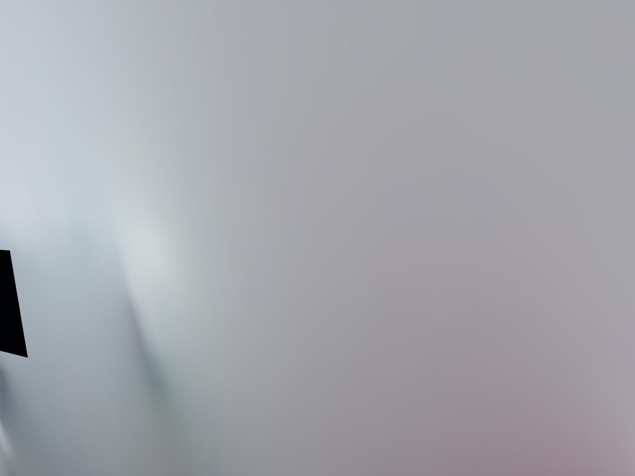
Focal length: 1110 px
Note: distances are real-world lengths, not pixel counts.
Between the point at [565, 168] and the point at [539, 302], the distance is 1.6 centimeters.
Seen from the camera, the point at [71, 400] lies at a depth of 25.5 centimeters.
The point at [539, 302] has a depth from the camera of 11.8 centimeters.
The camera is separated from the point at [363, 83] by 13.2 centimeters.
Seen from the camera, the point at [150, 403] lies at a depth of 21.6 centimeters.
Measured in 3D, the distance from the point at [363, 83] to the point at [150, 403] is 10.5 centimeters.
The estimated depth of the point at [213, 335] from the camera is 18.4 centimeters.
